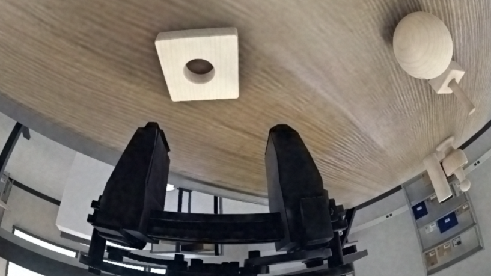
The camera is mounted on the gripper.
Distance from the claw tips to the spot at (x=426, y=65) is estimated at 12 centimetres.
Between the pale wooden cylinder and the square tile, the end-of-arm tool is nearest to the square tile.
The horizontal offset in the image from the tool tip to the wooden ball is 11 centimetres to the right.
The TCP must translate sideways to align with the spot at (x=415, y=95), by 18 centimetres to the right.
